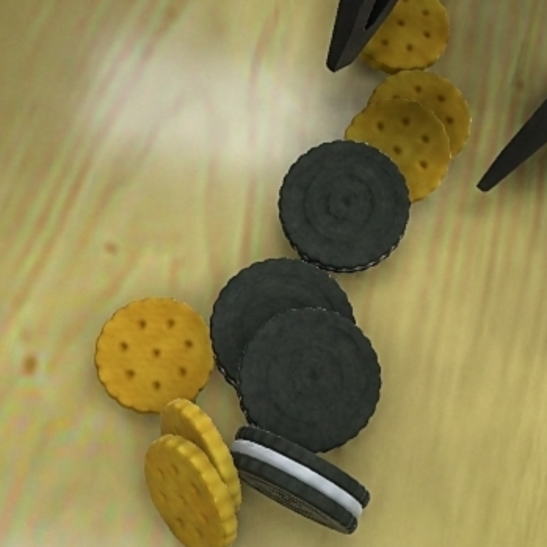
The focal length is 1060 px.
From the lens, the black sandwich biscuit seen at (x=348, y=199) is about 0.317 m away.
The depth at the surface at (x=55, y=46) is 0.342 m.
The depth of the yellow cracker seen at (x=166, y=351) is 0.311 m.
Relative to the camera, the surface at (x=38, y=210) sits at a depth of 0.327 m.
From the lens, the surface at (x=436, y=533) is about 0.307 m away.
In camera coordinates, the surface at (x=516, y=434) has a depth of 0.316 m.
The surface at (x=71, y=461) sits 0.307 m from the camera.
